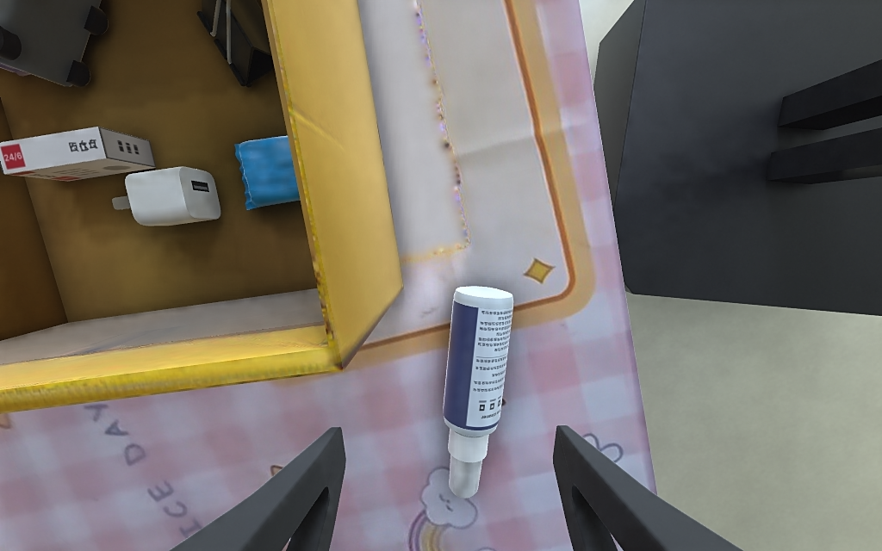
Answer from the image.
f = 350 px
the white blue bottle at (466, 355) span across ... 3 cm
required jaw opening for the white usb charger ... 3 cm
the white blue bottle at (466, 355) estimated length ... 10 cm
